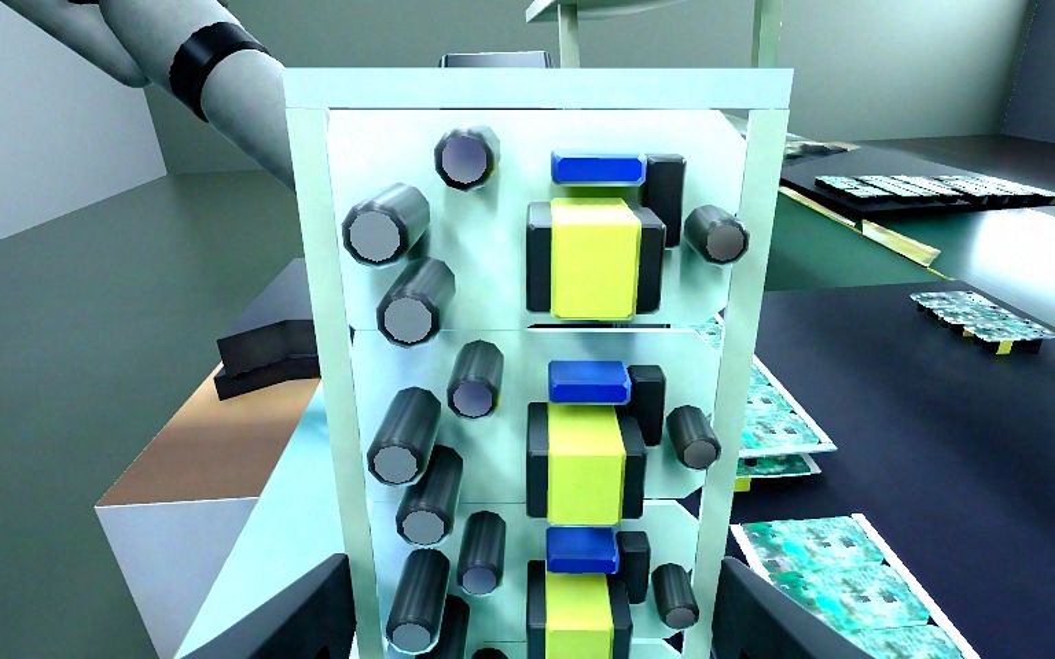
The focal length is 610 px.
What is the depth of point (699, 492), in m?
0.334
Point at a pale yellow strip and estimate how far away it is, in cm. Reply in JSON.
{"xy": [894, 242], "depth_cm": 87.6}
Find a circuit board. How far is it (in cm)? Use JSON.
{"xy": [938, 297], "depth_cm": 51.7}
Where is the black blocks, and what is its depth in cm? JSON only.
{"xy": [272, 376], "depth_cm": 92.2}
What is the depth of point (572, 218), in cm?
6.9
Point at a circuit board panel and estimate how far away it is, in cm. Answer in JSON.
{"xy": [430, 239], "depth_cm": 8.4}
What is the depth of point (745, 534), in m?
0.283
